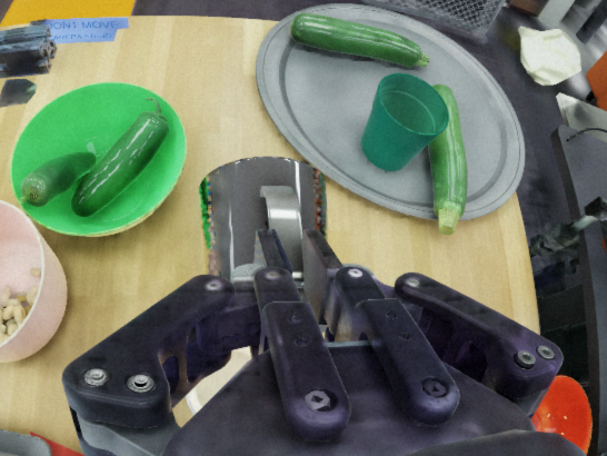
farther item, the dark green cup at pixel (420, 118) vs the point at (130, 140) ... dark green cup at pixel (420, 118)
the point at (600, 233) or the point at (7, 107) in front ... point at (7, 107)
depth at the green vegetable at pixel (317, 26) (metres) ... 0.468
